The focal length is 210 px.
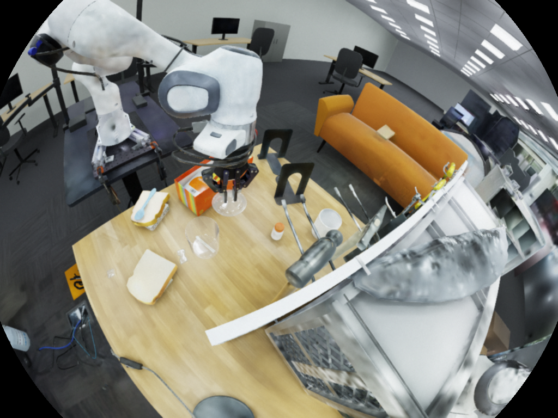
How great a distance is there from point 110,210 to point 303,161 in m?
1.89

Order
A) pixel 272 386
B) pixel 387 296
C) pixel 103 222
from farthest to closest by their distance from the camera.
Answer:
pixel 103 222 → pixel 272 386 → pixel 387 296

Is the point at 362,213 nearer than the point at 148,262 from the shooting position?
No

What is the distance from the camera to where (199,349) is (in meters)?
0.40

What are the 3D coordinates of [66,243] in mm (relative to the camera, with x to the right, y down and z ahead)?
(-1698, 272, 1010)

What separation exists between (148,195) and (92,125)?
757mm

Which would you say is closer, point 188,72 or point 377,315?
point 377,315

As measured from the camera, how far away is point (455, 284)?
0.18 m

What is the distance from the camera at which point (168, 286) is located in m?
0.48

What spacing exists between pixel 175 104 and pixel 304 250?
530mm

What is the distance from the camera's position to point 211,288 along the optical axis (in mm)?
506

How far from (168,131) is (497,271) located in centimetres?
119.3

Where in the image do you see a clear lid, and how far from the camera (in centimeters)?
(237,209), 51.9 centimeters

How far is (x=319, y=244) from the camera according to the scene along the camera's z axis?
0.21 meters

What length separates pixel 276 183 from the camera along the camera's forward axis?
31.11 inches

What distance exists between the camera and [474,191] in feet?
1.28

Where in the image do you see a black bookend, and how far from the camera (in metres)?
[282,183], 0.696 metres

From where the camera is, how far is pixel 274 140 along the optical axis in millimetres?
2256

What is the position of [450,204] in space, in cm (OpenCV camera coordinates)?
(34.2, -0.9, 31.5)
